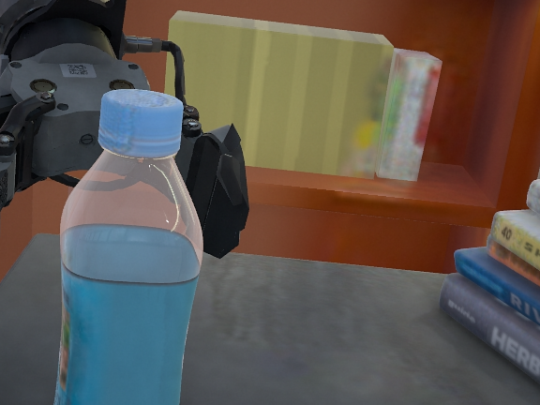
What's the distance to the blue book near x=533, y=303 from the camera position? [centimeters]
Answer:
49.2cm.
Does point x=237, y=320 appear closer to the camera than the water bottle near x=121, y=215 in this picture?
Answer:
No.
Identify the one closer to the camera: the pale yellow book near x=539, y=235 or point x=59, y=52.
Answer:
Point x=59, y=52.
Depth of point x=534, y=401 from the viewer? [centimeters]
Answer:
46.3cm.
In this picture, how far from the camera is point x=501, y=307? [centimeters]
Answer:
51.6cm.
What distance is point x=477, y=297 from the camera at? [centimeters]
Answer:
52.8cm.
